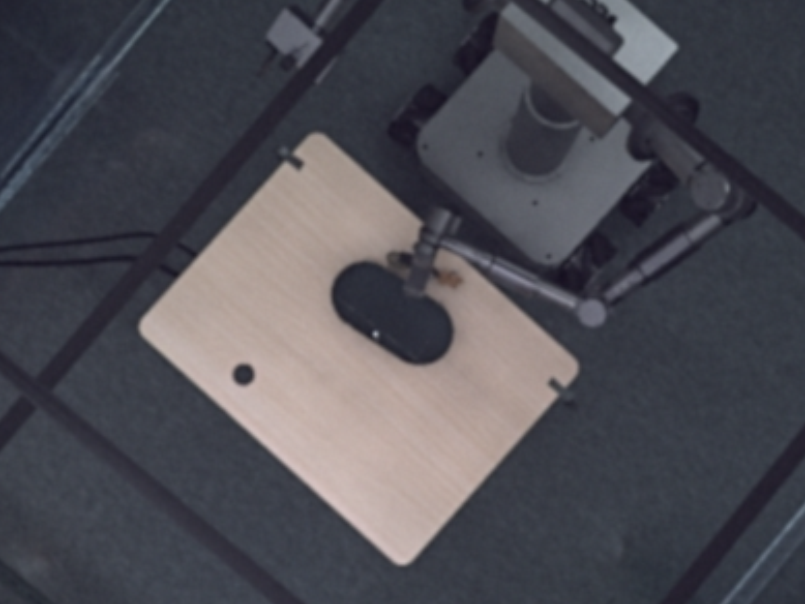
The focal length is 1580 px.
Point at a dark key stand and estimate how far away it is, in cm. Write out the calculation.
Location: (431, 325)
Edges: (335, 275), (448, 350)
Span in the image = √((448 − 335)² + (350 − 275)²) = 136 px
Physical span ≈ 30.3 cm
Depth = focal length × physical span / span in the image = 1580 × 30.3 / 136 = 352.0 cm
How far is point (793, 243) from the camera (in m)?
4.306
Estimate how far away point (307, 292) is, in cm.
351.9
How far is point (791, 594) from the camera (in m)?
4.243
